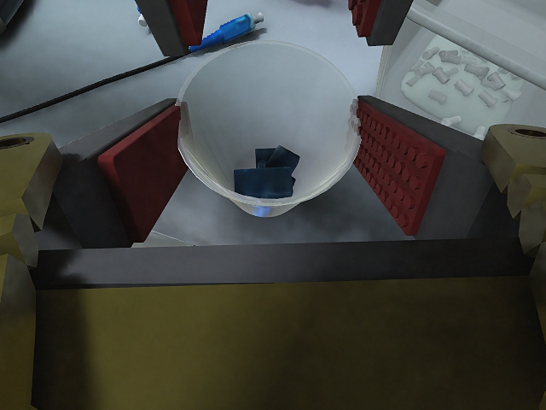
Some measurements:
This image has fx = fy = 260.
does the camera sit more than 2.9 inches from the clear cup at x=287, y=88
Yes
Depth check: is point x=386, y=219 in front of point x=90, y=38 from the camera's point of view?
Yes
What's the camera's distance to point x=171, y=133?
3.1 inches
Say the depth of point x=29, y=198.
1.0 inches
Point x=119, y=96 vs point x=520, y=283: is the first one nearer the camera?
No
Depth estimate for point x=261, y=17, please.
7.0 inches
